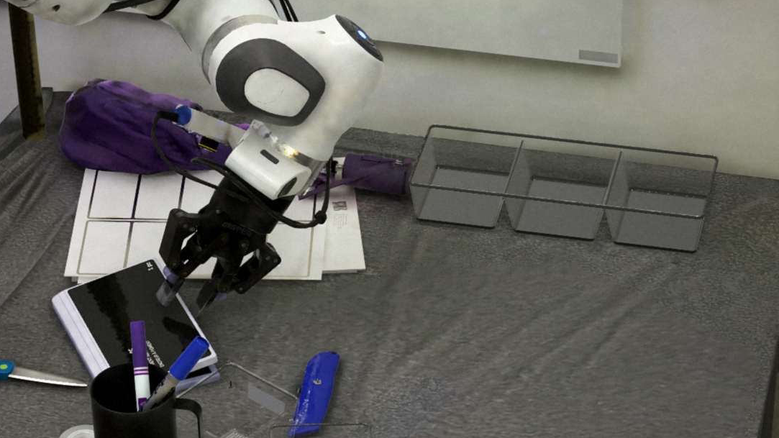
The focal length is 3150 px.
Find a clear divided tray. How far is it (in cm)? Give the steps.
Position in the image: (562, 183)
Edges: (412, 170), (707, 205)
Apparent span = sqrt((707 - 412)^2 + (205 - 170)^2) = 297 px
Physical span ≈ 33.2 cm
Distance = focal length * physical span / apparent span = 3150 * 33.2 / 297 = 352.1 cm
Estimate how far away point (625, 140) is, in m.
3.57
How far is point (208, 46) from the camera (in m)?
3.18
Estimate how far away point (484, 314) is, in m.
3.35
